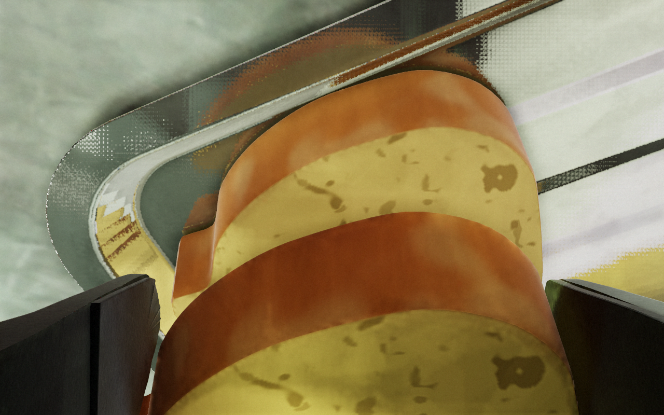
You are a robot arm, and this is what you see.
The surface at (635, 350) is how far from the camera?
9.6 centimeters
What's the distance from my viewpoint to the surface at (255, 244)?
16.1 centimeters
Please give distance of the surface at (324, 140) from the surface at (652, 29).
7.9 centimeters
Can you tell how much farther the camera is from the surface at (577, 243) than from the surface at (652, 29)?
3.3 centimeters
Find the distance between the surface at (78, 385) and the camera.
9.8 centimeters
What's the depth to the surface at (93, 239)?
17.2 centimeters
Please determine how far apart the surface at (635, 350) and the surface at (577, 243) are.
9.8 centimeters
